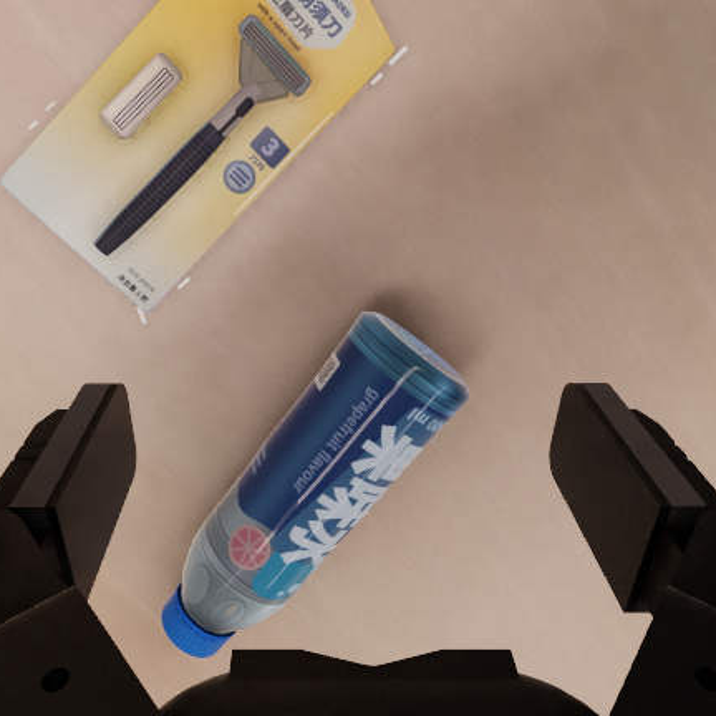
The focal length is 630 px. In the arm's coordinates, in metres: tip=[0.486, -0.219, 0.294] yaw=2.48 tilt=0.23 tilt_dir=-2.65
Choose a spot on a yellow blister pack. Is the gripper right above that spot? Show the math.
Yellow blister pack: at (96, 163)
Going straight down, the gripper lands at: (286, 262)
Offset right in the picture ≈ -0.091 m
Offset up in the picture ≈ 0.050 m
Picture right, in the arm's axes = (cos(yaw), sin(yaw)) = (cos(2.48), sin(2.48)) = (-0.789, 0.614)
Picture up, in the arm's axes = (-sin(yaw), cos(yaw)) = (-0.614, -0.789)
Move = offset right * picture right + offset up * picture up = -0.091 * (-0.789, 0.614) + 0.050 * (-0.614, -0.789) = (0.041, -0.095) m
Goal = tip + move = (0.486, -0.219) + (0.041, -0.095) = (0.527, -0.314) m
Length of the move = sqrt(0.041^2 + (-0.095)^2) = 0.103 m
Lined up (within 0.02 m)? 0.103 >= 0.02, so no
